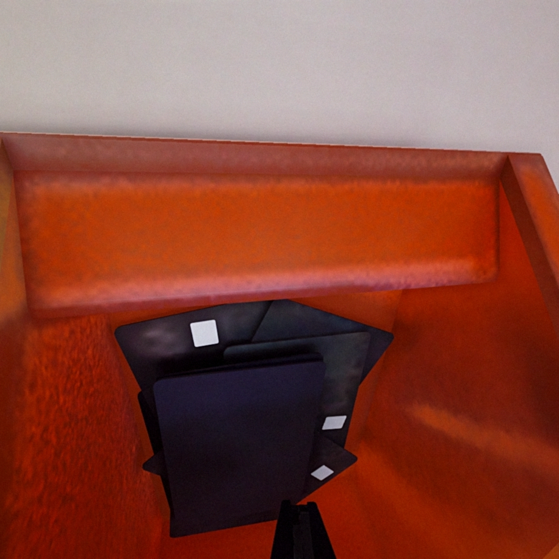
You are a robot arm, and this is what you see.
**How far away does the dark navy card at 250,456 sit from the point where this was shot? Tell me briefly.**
Estimated at 11.2 centimeters.

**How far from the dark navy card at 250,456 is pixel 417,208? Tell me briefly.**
Roughly 10.3 centimeters in a straight line.

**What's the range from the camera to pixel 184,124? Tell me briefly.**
Somewhere near 7.5 centimeters.

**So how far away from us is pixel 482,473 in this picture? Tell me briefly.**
Looks like 8.4 centimeters.

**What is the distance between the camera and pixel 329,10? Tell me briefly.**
Around 7.1 centimeters.

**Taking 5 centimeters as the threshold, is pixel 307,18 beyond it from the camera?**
Yep.

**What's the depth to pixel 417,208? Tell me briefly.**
Maybe 6.8 centimeters.

